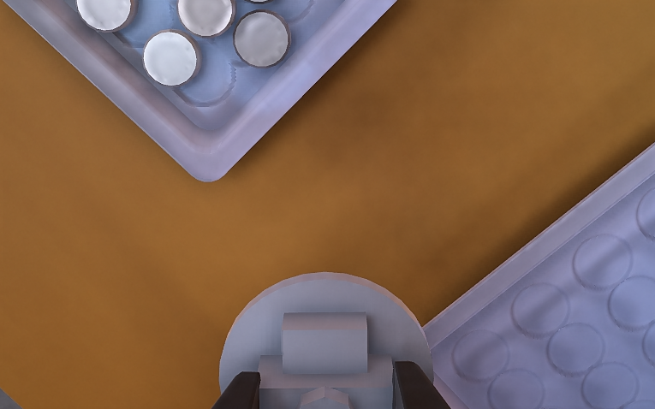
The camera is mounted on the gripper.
Operator: What distance is the surface at (617, 60) from the camera at? Tell me briefly.
Robot: Close to 17.1 centimetres.
Operator: How far does the surface at (528, 38) lie from the point of view of this shot? Answer in a sentence.
Robot: The camera is 17.0 centimetres from the surface at (528, 38).
Operator: Let me know the depth of the surface at (215, 230). Tell me briefly.
Robot: Maybe 18.4 centimetres.
Operator: how far away is the surface at (528, 38) from the surface at (610, 324)
Tell me briefly.
Robot: Close to 6.5 centimetres.
Operator: distance camera the surface at (600, 103)
Tell me briefly.
Robot: Close to 17.4 centimetres.
Operator: Where along the depth axis is the surface at (610, 324), counting from the camera? Answer in a sentence.
Robot: That's 17.2 centimetres.
Operator: Does the gap between the lens and the surface at (447, 398) exceed 7 centimetres?
Robot: Yes.
Operator: For the log: distance between the surface at (249, 83) and the surface at (617, 60)? Tell me briefly.
Robot: Approximately 8.0 centimetres.
